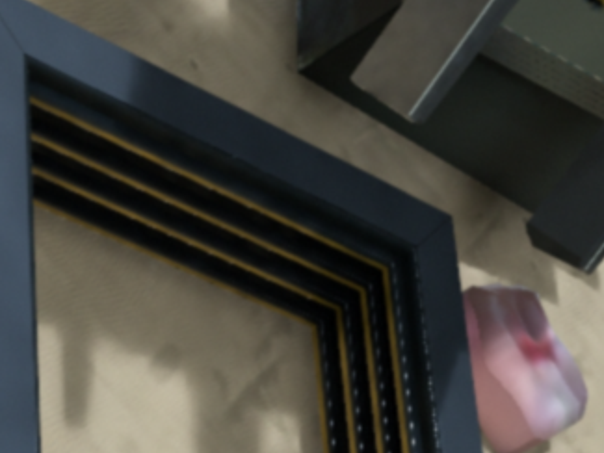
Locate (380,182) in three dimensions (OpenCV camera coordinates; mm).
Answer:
(26, -14, 896)

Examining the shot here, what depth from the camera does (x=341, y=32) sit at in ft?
3.189

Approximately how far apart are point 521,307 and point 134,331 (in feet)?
0.593

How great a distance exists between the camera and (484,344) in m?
0.959

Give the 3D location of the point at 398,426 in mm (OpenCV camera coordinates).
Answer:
(31, 64, 872)

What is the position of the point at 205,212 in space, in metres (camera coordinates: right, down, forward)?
(-0.030, -0.004, 0.853)

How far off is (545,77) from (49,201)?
0.661 ft

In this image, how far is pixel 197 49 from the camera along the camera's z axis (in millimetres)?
945

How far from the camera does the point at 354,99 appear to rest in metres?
0.995

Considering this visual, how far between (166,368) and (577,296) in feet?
0.820

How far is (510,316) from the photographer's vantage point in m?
0.966

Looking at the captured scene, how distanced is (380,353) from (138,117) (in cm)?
12.4

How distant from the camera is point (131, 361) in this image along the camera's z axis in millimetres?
845

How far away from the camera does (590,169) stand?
0.850 m

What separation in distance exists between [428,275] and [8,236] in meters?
0.188

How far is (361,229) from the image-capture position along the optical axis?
2.886ft

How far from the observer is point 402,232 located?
0.892m
